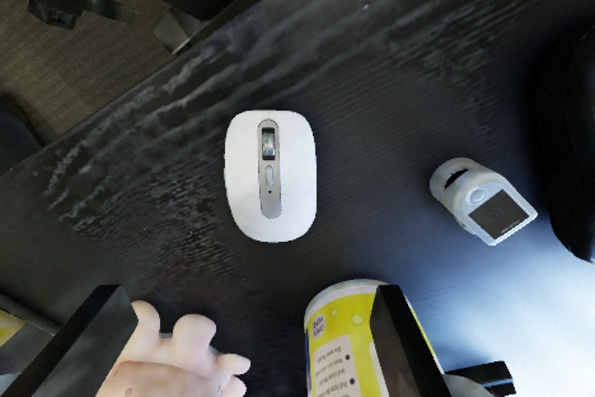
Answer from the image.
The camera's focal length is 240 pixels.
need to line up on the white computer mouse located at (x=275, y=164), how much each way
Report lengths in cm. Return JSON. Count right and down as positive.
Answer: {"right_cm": 0.4, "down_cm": -2.3}
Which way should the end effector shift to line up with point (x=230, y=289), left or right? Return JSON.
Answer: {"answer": "left"}
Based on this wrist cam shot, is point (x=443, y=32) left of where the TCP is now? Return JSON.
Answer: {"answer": false}
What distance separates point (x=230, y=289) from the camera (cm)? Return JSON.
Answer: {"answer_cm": 23.5}
